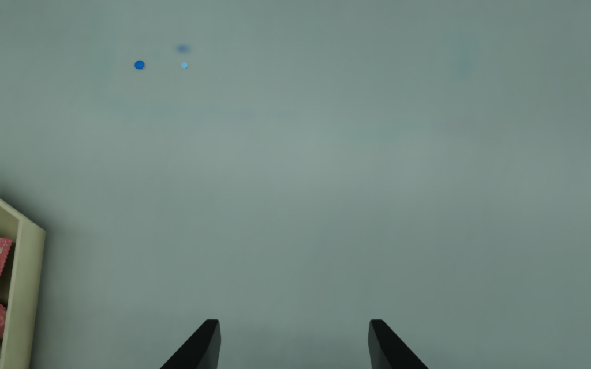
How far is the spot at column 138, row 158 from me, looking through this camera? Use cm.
It's 25.3 centimetres away.
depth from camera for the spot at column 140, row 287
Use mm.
Somewhere near 240 millimetres.
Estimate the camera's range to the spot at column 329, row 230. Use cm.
23.1 centimetres.
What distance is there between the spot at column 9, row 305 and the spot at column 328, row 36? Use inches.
Estimated: 10.7 inches.
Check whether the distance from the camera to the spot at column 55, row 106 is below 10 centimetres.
Nope
